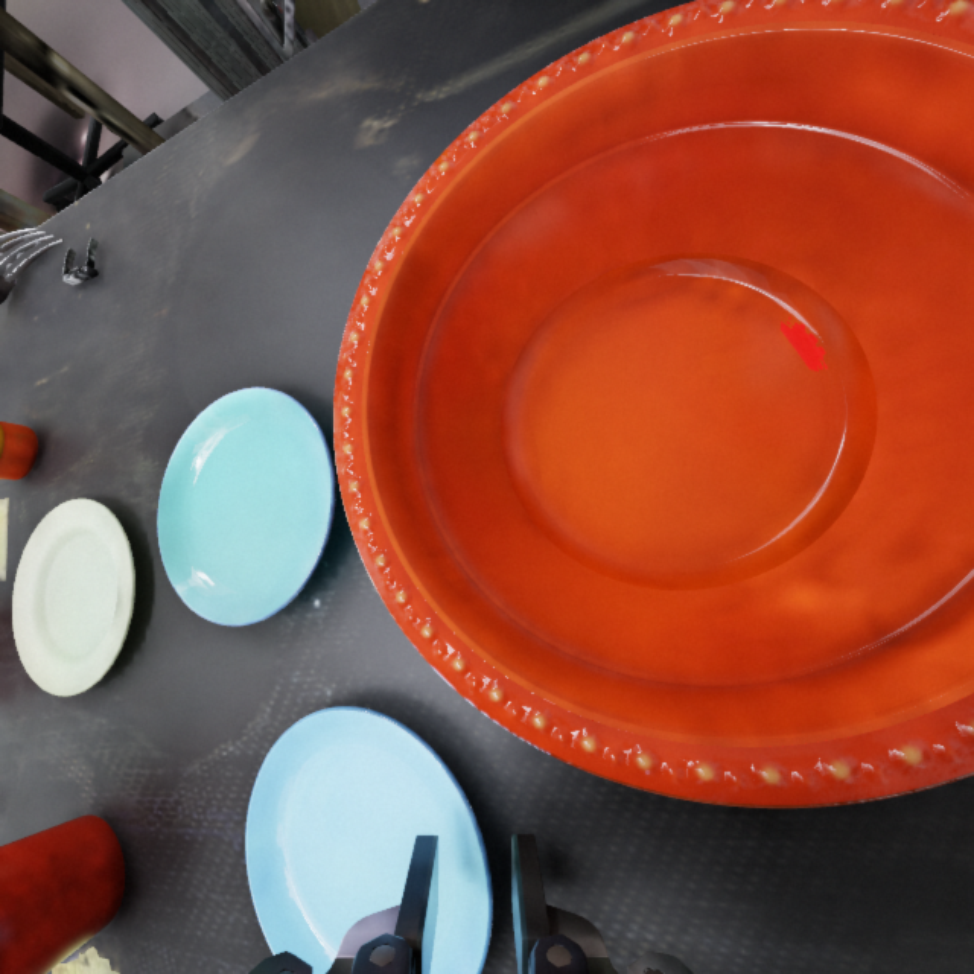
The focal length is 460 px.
Please report the left/right offset of the turquoise plate at (x=224, y=487) from the gripper. No need to be exact.

5 in to the left to line up with the turquoise plate at (x=224, y=487).

How far is the turquoise plate at (x=224, y=487) beyond where the jaws currently end, along the gripper axis? No need to be exact.

2 in in the pointing direction.

The silver utensil at (x=6, y=286): how far in front of the fingers, along the direction the hand points? No need to be exact.

5 in or so.

What's the sideways correction so the jaws line up with the silver utensil at (x=6, y=286)? No need to be exact.

12 in to the left, roughly.

how far is the pale plate at (x=75, y=542) away from the gripper tips
No need to be exact.

approx 10 in

In the wrist view, how should the gripper be shifted to sit in line with the surface at (x=216, y=300)? No need to be exact.

You'd go 5 in to the left and 9 in up.

Give the horizontal offset in the image from the fingertips to the surface at (x=356, y=64). No need to be exact.

Should be 2 in to the left.

What's the distance from my viewpoint to the surface at (x=216, y=300)? No need to be exact.

The camera is 9 in from the surface at (x=216, y=300).

